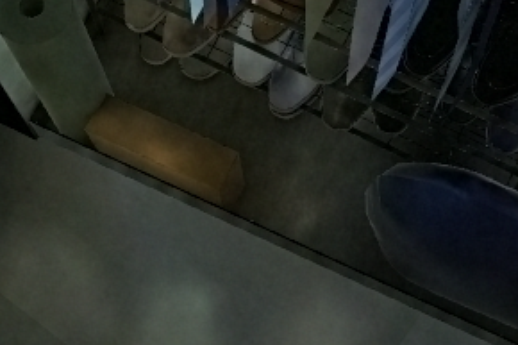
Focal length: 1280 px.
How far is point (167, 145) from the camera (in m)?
2.328
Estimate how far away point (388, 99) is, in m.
2.441
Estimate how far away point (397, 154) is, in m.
2.450
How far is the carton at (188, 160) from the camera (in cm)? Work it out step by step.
Actual span: about 32.9 cm
Edge pixels: (91, 116), (243, 185)
Apparent span = sqrt((243 - 91)^2 + (185 - 116)^2) = 167 px
Depth = focal length * actual span / apparent span = 1280 * 32.9 / 167 = 252.2 cm
